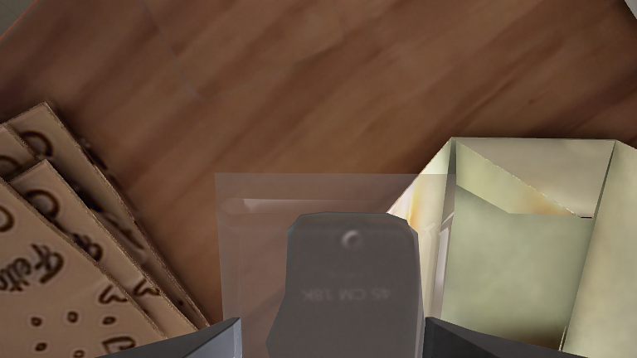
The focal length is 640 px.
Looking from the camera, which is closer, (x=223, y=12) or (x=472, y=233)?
(x=223, y=12)

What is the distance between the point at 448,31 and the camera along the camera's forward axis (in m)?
0.272

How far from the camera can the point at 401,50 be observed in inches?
10.85

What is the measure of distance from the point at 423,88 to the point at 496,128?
0.132 feet

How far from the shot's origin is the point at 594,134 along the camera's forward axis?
298 millimetres

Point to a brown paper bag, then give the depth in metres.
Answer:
[54,188], 0.285 metres

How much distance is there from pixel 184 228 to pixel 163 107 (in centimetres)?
6.3

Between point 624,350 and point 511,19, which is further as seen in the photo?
point 624,350

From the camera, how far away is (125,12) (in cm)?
26.4

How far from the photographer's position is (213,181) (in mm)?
302

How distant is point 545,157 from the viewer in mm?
279

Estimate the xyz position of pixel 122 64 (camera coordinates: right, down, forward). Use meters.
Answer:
(-0.083, -0.049, 0.274)

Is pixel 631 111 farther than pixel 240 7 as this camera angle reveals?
Yes

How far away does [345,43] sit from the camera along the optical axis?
273 millimetres

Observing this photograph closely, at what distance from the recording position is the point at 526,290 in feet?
1.101

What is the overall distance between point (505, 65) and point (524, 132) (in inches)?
1.35

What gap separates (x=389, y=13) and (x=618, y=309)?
18.3 cm

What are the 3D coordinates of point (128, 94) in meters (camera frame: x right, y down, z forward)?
(-0.083, -0.037, 0.281)
